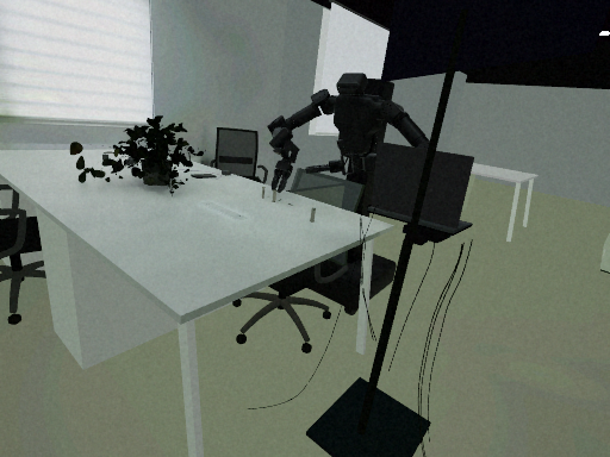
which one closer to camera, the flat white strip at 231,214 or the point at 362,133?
The flat white strip at 231,214, it seems.
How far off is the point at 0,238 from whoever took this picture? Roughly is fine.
1.7 meters, roughly.
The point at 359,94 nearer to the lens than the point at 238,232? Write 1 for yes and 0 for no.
0
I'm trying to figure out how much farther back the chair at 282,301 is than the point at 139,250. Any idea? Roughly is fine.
Around 0.9 meters deeper.
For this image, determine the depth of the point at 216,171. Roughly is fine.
I'd estimate 2.4 meters.
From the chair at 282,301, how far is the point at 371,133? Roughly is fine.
My estimate is 1.1 meters.
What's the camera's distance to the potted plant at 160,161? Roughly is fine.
Roughly 1.8 meters from the viewpoint.
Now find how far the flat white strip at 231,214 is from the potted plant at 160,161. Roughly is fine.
Just about 0.6 meters.
